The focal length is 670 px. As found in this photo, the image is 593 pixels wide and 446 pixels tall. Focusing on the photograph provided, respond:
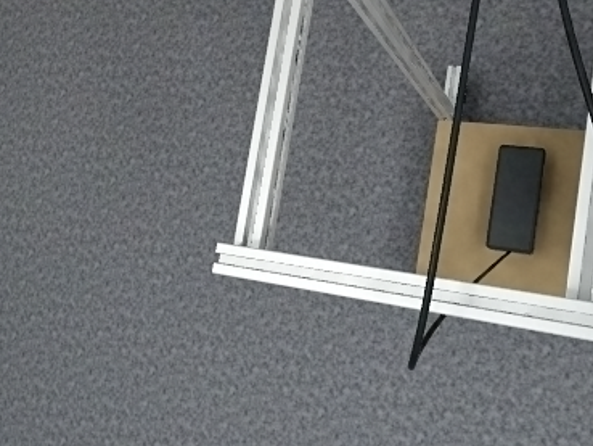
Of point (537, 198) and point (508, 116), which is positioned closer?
point (537, 198)

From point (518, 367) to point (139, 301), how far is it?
2.161ft

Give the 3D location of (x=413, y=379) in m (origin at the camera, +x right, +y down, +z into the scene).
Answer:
(0.178, 0.235, 1.009)

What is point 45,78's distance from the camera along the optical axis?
4.482 feet

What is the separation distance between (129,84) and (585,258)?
1.071 m

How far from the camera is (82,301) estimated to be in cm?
126.6

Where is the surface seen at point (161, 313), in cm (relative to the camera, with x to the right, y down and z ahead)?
(-23.6, 15.8, 119.7)

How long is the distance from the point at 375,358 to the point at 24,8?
3.352ft

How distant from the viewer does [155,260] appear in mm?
1214

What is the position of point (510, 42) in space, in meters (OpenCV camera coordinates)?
(0.330, -0.277, 1.006)

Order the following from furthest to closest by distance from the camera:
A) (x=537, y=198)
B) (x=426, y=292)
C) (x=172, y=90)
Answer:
(x=172, y=90)
(x=537, y=198)
(x=426, y=292)

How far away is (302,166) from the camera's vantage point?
1121 millimetres

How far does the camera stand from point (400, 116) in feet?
3.486

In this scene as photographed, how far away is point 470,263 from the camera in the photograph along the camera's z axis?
909 millimetres

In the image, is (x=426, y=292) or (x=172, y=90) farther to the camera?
(x=172, y=90)

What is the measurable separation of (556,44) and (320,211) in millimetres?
447

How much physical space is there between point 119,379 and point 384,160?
60.9cm

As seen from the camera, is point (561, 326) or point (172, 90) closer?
point (561, 326)

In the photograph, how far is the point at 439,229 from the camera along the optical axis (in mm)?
331

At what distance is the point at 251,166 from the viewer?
1.475 ft

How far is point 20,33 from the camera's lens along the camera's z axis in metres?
1.408

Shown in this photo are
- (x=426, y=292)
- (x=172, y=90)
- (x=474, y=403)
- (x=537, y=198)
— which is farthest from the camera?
(x=172, y=90)

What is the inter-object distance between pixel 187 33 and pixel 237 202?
34.2 cm
